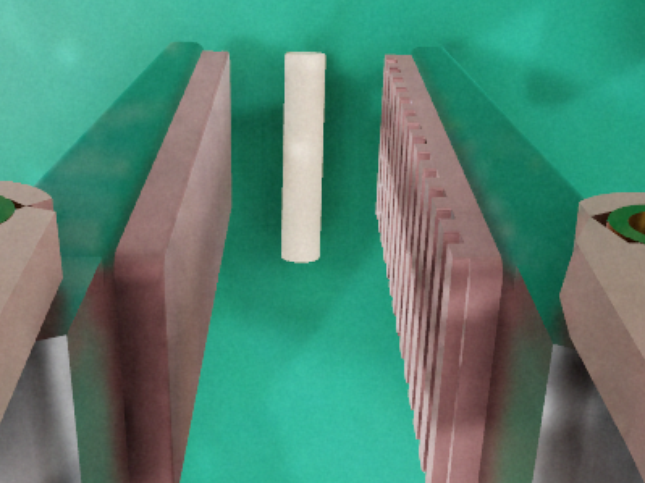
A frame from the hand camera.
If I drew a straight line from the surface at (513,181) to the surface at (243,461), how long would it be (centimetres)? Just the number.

8.3

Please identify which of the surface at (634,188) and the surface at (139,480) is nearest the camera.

surface at (139,480)

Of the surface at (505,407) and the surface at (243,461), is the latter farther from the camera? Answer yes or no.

Yes.

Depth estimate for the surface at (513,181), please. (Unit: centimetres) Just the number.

6.9

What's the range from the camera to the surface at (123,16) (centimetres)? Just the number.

12.3

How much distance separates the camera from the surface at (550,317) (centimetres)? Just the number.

4.9

